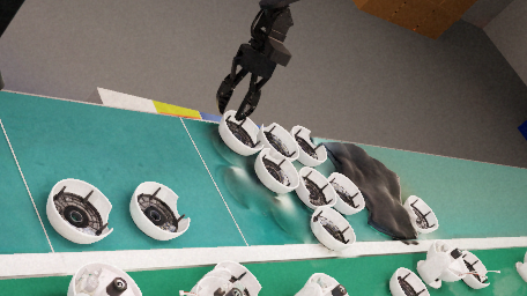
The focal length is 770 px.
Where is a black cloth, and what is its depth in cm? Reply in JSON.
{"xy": [378, 199], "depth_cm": 209.5}
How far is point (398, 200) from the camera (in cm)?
220.0
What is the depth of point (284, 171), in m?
1.868
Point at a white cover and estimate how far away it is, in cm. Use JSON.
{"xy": [240, 142], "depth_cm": 176.4}
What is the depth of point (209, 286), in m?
1.343
